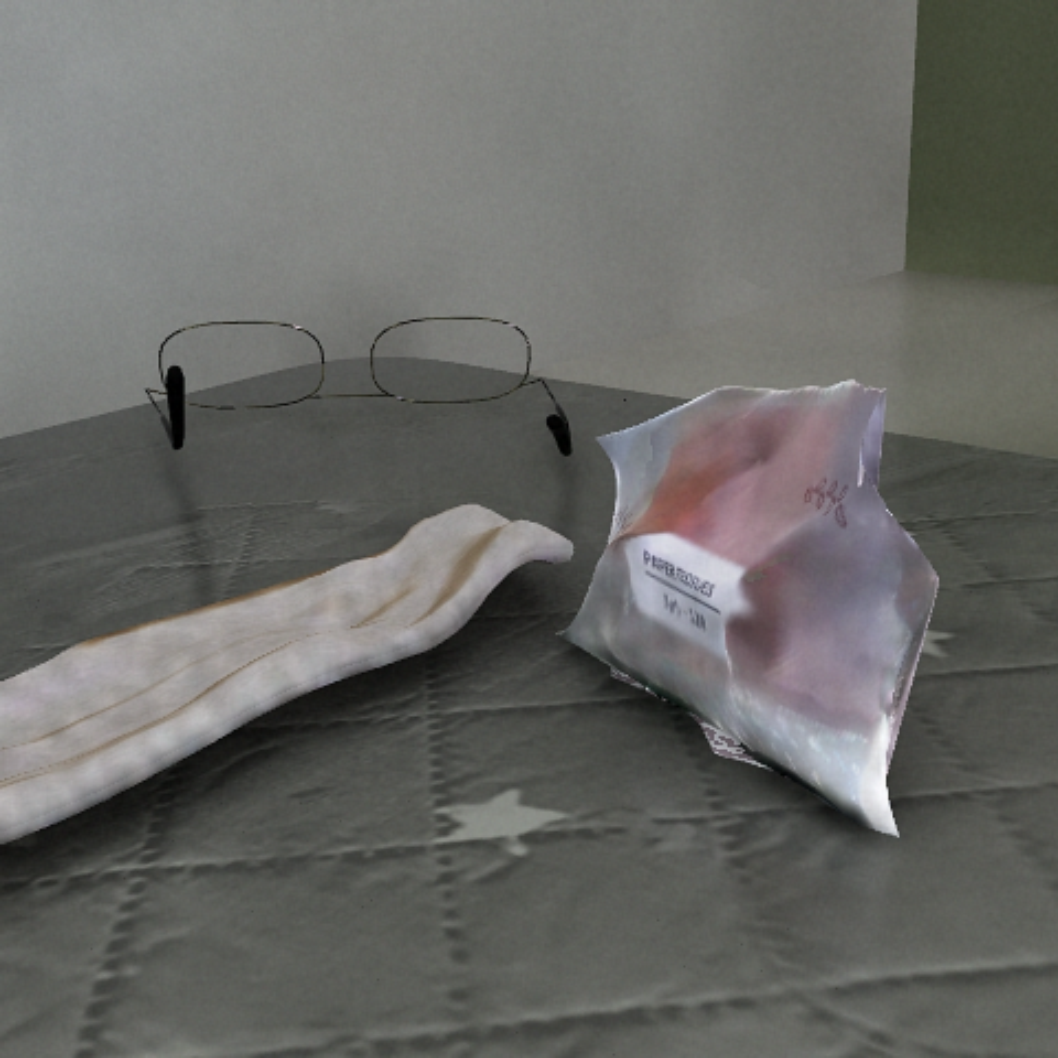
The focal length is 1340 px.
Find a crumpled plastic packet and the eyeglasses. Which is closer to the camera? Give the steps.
Crumpled plastic packet: pixel (825, 609), depth ≈ 25.4 cm
Eyeglasses: pixel (267, 355), depth ≈ 52.5 cm
Depths: 25.4 < 52.5
Answer: crumpled plastic packet
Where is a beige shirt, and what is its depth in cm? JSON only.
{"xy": [234, 646], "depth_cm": 31.2}
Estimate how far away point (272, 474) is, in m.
0.458
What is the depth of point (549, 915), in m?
0.225
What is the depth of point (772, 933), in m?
0.221
